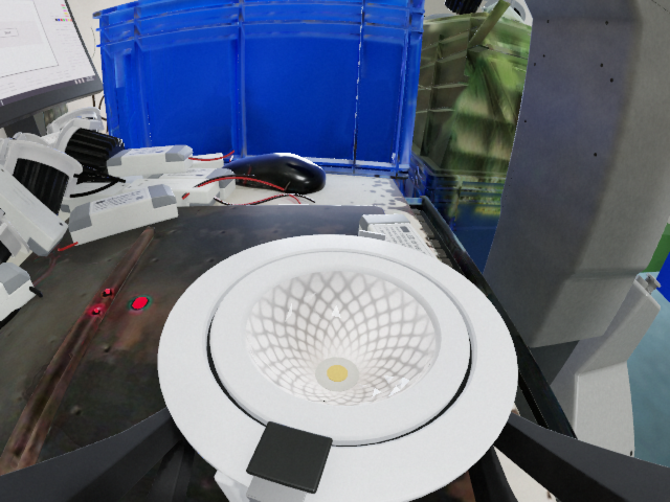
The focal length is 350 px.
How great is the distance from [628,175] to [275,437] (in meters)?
0.37

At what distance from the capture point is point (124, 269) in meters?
0.19

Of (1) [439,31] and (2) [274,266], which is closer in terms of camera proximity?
(2) [274,266]

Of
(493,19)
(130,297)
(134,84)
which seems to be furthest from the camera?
(493,19)

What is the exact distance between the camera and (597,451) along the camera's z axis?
0.169 feet

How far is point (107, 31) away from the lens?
0.31 m

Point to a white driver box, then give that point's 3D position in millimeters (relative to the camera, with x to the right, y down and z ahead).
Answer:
(143,205), at (-150, -36, 244)

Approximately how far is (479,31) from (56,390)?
2.025 feet

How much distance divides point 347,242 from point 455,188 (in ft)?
1.85

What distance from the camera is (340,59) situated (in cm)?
33.6

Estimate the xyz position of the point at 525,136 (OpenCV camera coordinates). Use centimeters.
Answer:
(24.2, -14.6, 38.3)

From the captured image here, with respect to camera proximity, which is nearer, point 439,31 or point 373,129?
point 373,129

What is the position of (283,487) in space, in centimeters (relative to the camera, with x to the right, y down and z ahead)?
(-0.8, 3.7, 4.6)

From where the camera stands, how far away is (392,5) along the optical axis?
0.956 ft

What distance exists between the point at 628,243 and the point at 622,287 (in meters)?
0.09

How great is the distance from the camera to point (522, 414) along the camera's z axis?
0.19 m

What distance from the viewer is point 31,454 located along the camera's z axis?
84 mm

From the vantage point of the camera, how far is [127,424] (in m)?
0.11
